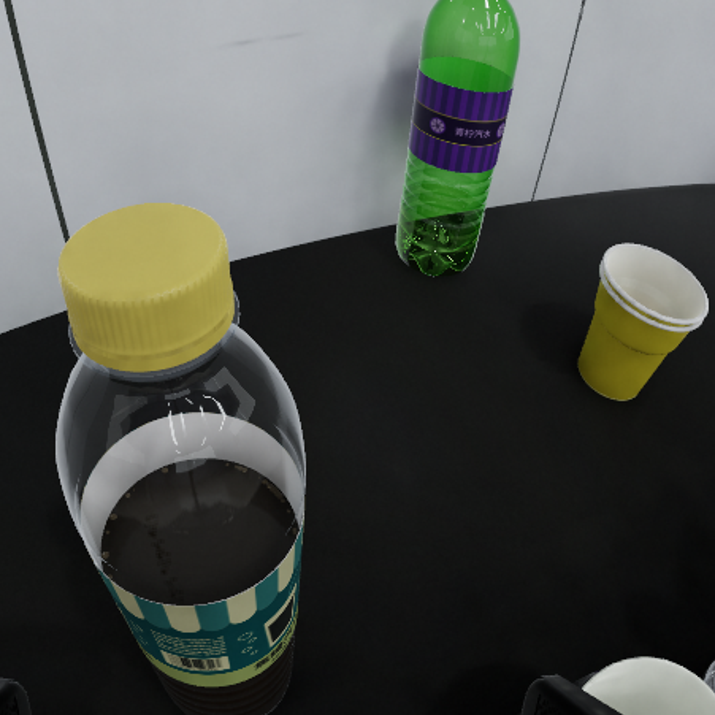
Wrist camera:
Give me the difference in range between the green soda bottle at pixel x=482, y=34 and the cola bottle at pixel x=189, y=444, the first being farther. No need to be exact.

24 centimetres

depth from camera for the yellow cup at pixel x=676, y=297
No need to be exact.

42 centimetres

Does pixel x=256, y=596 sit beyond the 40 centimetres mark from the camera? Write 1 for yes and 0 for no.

0

